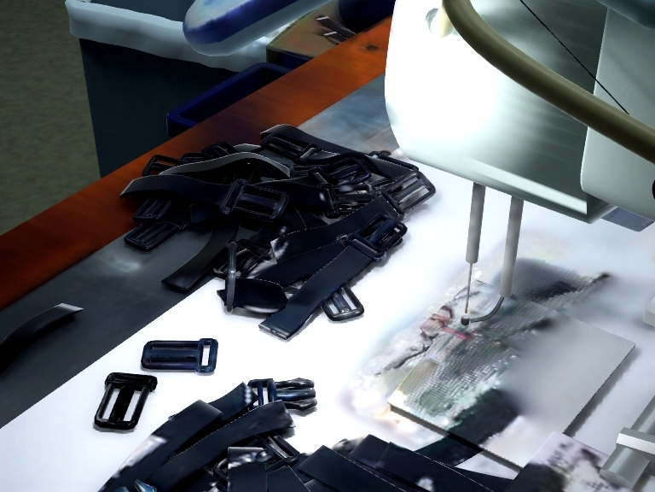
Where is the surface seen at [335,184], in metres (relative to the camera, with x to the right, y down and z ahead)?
(0.006, -0.043, 0.791)

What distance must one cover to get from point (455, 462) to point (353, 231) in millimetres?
216

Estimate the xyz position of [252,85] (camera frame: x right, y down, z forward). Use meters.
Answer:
(-0.099, -0.210, 1.470)

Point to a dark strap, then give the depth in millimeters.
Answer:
(275,418), 604 millimeters

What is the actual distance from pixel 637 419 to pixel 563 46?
0.733ft

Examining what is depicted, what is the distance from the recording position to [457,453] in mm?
594

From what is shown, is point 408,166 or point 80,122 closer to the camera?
point 408,166

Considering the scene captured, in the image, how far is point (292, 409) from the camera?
0.619 m

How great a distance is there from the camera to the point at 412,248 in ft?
2.474

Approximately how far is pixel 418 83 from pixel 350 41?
51.3 cm

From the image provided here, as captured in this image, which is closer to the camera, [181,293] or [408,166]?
[181,293]

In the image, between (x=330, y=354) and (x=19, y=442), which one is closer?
(x=19, y=442)

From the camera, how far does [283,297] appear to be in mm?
695

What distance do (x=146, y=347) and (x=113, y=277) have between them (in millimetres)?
85

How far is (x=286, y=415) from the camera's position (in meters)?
0.608

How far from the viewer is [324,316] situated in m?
0.692

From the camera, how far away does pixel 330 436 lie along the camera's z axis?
605 millimetres

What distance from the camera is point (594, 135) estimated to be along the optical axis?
499mm

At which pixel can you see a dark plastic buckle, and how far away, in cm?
(188,354), 65.3 cm
